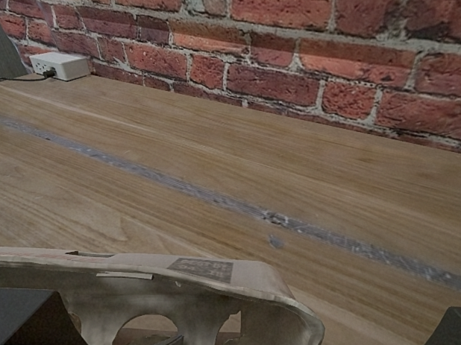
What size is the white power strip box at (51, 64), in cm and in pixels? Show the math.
True size ≈ 15.7 cm
Edges: (30, 60), (90, 72)
Apparent size = sqrt((90 - 30)^2 + (72 - 60)^2) = 61 px
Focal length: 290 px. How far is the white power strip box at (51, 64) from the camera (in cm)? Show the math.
Depth = focal length * true size / apparent size = 290 * 15.7 / 61 = 74.6 cm
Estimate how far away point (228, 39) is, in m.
0.56
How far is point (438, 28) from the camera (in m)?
0.41
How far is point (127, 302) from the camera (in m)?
0.14
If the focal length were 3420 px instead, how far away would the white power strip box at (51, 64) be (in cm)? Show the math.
Depth = focal length * true size / apparent size = 3420 * 15.7 / 61 = 880.2 cm
